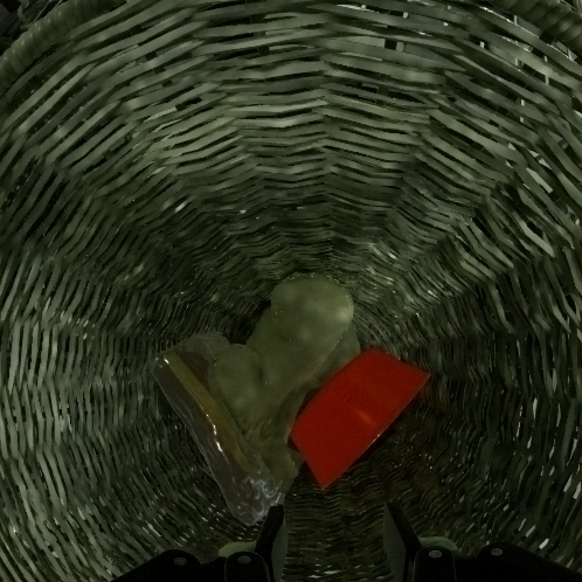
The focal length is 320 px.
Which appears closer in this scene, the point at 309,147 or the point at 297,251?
the point at 309,147

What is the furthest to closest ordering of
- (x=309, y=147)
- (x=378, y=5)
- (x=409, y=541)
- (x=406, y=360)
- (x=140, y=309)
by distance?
(x=406, y=360) > (x=140, y=309) > (x=309, y=147) > (x=409, y=541) > (x=378, y=5)

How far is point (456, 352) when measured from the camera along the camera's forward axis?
18.5cm

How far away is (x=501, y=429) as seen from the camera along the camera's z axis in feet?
0.425

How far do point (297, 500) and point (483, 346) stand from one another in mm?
192

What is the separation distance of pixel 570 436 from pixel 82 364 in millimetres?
234

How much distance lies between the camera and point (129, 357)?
0.579 feet

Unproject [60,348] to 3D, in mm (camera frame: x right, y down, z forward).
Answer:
(-117, 28, 129)

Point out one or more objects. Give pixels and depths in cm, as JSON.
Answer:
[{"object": "clear plastic packet", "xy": [240, 492], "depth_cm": 18.6}, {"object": "red container", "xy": [353, 424], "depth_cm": 17.2}, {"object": "wicker basket", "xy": [255, 268], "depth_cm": 23.1}]

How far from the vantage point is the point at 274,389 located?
0.673 feet

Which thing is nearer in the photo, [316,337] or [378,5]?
[378,5]

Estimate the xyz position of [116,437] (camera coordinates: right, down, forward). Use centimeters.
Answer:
(-10.8, 8.7, 15.9)

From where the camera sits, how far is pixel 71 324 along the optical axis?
0.439ft

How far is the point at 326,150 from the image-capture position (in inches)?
4.67

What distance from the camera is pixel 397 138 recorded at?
0.098m

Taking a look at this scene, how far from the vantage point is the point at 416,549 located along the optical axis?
0.230 ft

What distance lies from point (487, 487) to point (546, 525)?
0.049 meters

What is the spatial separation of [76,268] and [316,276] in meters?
0.142
